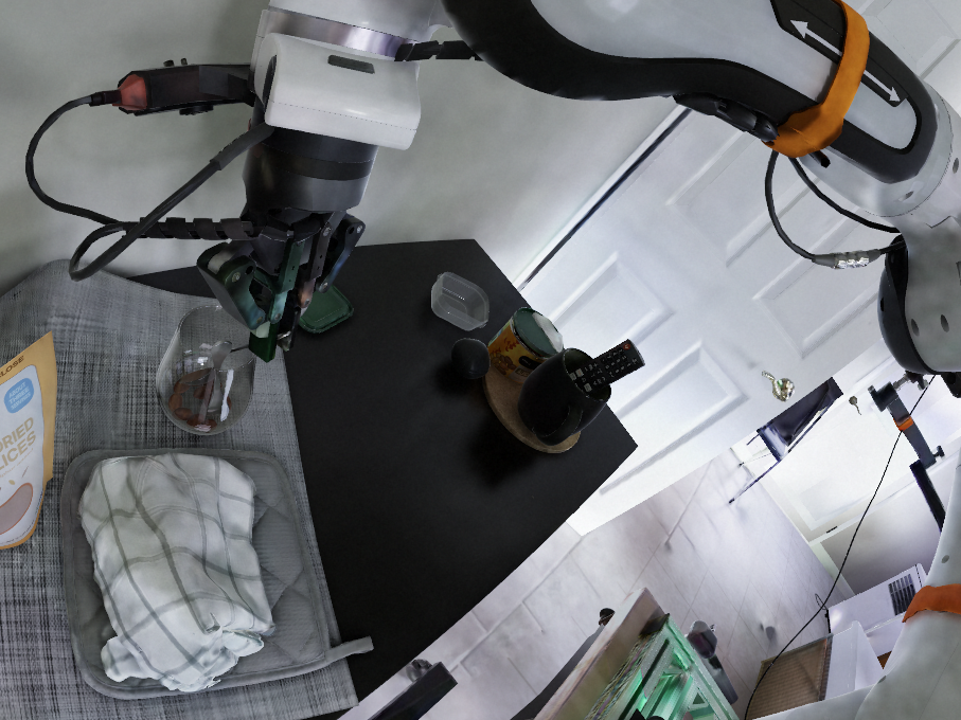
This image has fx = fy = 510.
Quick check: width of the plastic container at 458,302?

9.4 centimetres

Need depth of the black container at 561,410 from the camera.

63.4 centimetres

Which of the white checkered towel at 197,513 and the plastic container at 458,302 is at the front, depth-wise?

the white checkered towel

